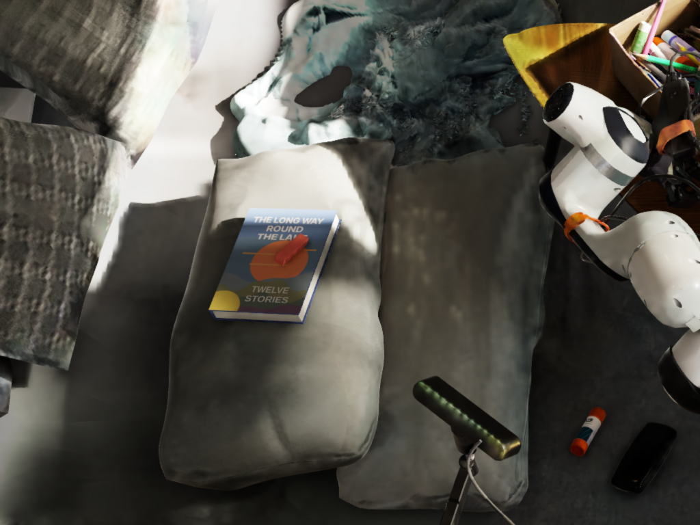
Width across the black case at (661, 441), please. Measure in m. 0.07 m
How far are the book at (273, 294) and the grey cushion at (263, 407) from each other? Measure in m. 0.21 m
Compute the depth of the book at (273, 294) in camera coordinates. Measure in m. 3.49 m
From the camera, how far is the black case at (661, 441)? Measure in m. 3.48 m
